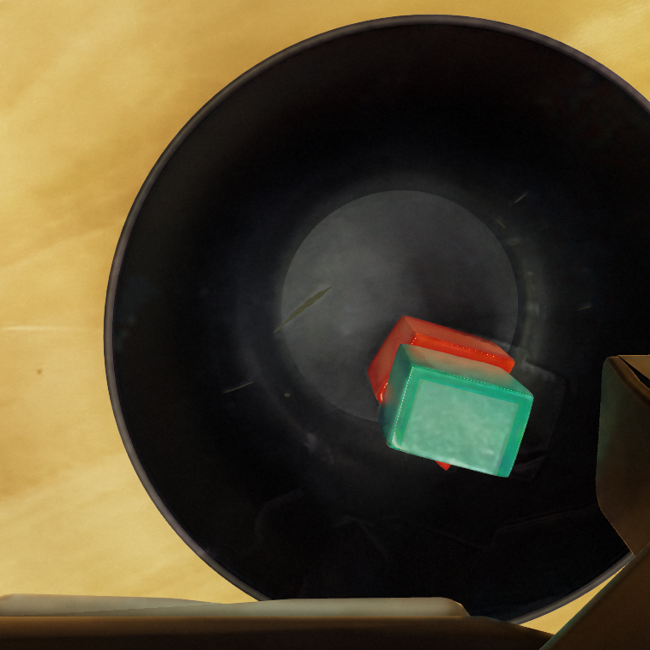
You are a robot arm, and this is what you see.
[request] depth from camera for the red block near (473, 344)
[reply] About 25.4 centimeters.
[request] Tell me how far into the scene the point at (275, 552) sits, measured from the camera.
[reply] About 24.9 centimeters.
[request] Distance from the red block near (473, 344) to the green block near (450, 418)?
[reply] About 4.9 centimeters.
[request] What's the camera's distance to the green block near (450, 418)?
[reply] About 21.1 centimeters.
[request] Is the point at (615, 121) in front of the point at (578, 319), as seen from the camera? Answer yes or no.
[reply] Yes.
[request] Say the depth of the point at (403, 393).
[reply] About 21.0 centimeters.
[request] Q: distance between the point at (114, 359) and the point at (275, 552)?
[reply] About 7.9 centimeters.
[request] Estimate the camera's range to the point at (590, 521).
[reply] About 24.9 centimeters.
